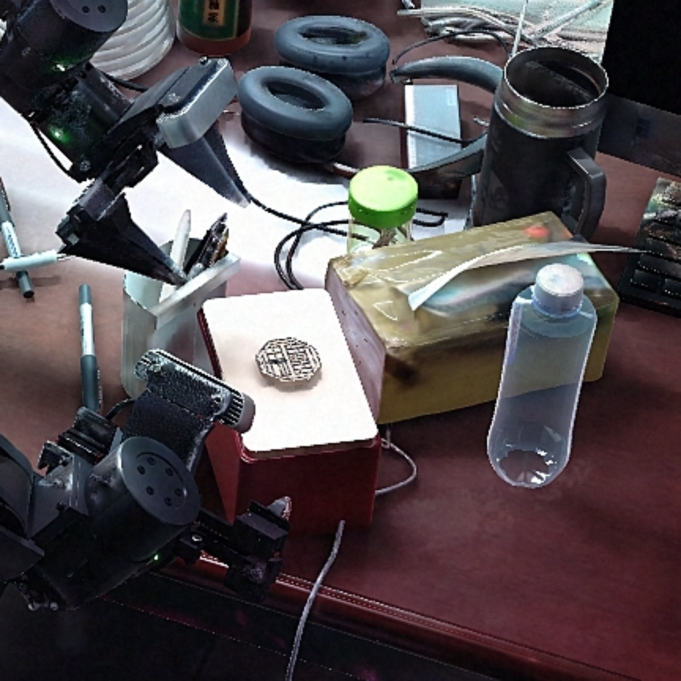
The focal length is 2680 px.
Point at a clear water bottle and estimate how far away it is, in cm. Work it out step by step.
Position in the image: (546, 412)
Edges: (501, 381), (578, 395)
Size in pixels = √((578 − 501)² + (395 − 381)²) = 78 px
True size ≈ 5.1 cm
Depth = focal length × true size / size in pixels = 2680 × 5.1 / 78 = 175.2 cm
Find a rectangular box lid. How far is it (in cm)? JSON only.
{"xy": [297, 330], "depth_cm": 183.1}
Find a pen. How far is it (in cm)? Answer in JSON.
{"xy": [37, 260], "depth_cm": 198.0}
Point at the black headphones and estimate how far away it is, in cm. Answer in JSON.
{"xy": [312, 60], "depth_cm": 211.4}
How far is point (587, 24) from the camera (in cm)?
218.1
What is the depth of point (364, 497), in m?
1.792
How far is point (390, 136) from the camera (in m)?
2.125
